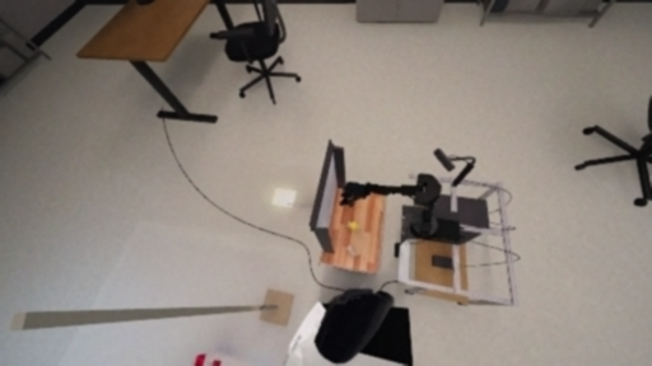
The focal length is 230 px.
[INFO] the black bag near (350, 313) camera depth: 88.2 centimeters.
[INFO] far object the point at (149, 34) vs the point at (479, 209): The point at (149, 34).
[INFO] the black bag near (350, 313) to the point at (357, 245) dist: 28.9 centimeters.
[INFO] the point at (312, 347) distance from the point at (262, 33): 229.9 centimeters.
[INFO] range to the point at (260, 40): 199.8 centimeters.
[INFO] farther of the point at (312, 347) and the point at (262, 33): The point at (262, 33).
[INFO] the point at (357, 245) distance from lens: 108.5 centimeters.
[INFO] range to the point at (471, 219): 115.2 centimeters.
